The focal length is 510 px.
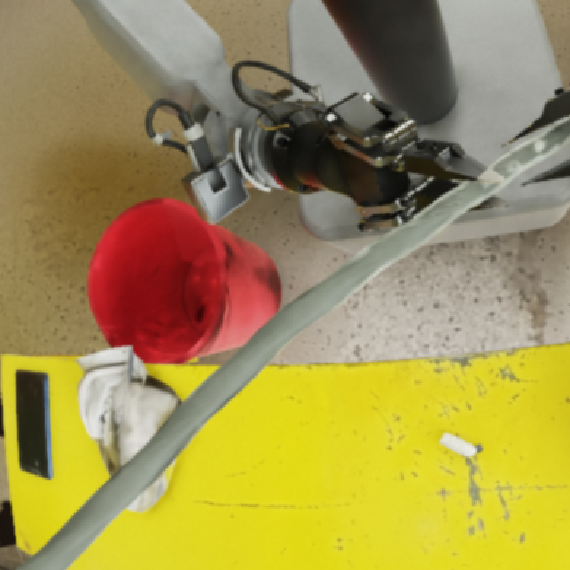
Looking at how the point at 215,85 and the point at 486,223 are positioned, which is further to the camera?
the point at 486,223

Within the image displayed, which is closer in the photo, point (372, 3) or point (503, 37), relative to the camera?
point (372, 3)

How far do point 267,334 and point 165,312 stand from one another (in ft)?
3.168

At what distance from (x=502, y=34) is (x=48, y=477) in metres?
0.989

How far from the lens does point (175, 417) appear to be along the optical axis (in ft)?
0.657

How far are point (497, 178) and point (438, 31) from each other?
413mm

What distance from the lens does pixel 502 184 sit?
24.1cm

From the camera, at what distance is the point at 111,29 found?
411 mm

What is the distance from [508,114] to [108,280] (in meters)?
0.820

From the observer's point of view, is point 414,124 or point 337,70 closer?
point 414,124

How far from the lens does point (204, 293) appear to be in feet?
3.911

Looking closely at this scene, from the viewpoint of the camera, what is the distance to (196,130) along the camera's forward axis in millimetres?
371

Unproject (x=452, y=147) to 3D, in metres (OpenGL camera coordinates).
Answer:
(0.089, 0.071, -0.250)

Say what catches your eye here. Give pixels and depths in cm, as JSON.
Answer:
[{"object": "black phone", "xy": [37, 410], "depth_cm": 65.9}]

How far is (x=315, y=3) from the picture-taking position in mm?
858

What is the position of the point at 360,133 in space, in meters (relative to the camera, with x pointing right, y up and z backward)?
(0.044, 0.086, -0.278)

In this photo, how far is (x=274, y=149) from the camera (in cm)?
36.5

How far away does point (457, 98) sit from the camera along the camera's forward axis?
29.12 inches
